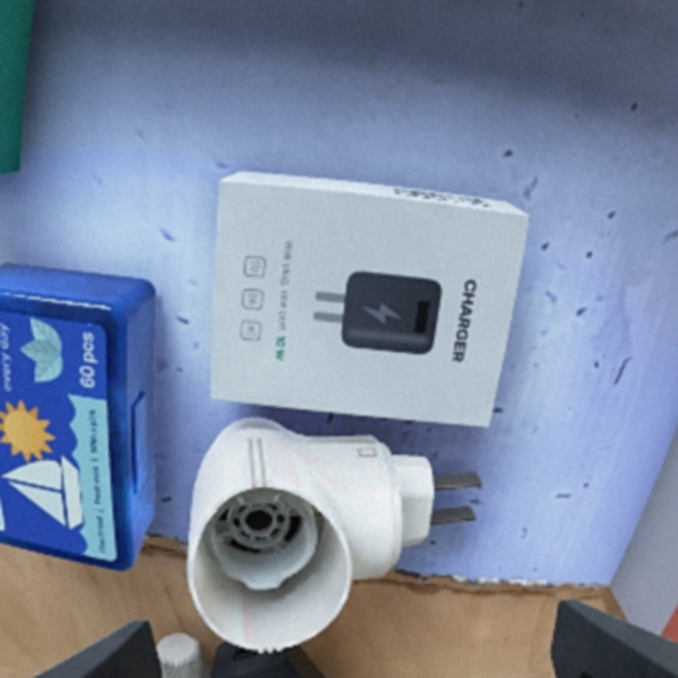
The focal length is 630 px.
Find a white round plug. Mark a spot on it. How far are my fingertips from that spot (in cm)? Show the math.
Where the fingertips would meet: at (356, 645), depth ~ 10.4 cm
White round plug: at (263, 580), depth ~ 15.7 cm
Forward = object depth - fingertip depth = 15.7 - 10.4 = 5.3 cm
Right of the fingertips ~ -2.5 cm
Down from the fingertips ~ 0.8 cm
Total distance = sqrt(forward**2 + right**2 + down**2) = sqrt(5.3**2 + (-2.5)**2 + 0.8**2) = 5.9 cm
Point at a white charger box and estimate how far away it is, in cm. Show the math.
Position in the image: (336, 293)
Edge pixels: (213, 284), (511, 314)
Size in the image = sqrt((511 - 213)**2 + (314 - 284)**2) = 300 px
Real size ~ 7.2 cm
Distance = focal length * real size / size in the image = 630 * 7.2 / 300 = 15.1 cm
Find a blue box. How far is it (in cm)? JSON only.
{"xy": [39, 435], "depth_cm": 15.3}
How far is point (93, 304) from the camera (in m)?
0.142
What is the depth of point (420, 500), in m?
0.165
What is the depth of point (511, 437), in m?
0.188
